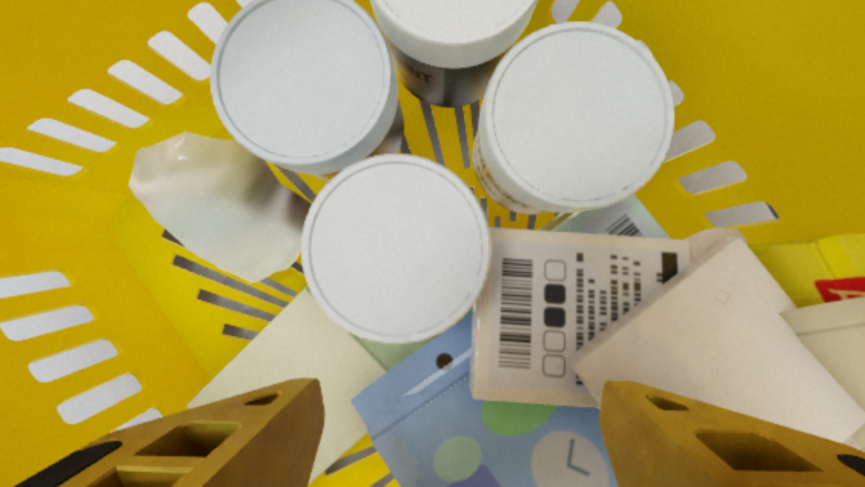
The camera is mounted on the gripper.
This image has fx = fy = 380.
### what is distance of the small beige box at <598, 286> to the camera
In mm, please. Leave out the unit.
125

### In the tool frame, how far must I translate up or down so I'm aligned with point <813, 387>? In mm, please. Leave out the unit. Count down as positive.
21

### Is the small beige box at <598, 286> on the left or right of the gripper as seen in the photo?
right

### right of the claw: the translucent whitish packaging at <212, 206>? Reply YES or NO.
NO

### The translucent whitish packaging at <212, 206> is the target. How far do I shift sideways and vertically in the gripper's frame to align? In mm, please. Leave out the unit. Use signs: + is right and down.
-82, -27

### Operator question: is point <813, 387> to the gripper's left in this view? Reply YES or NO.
NO

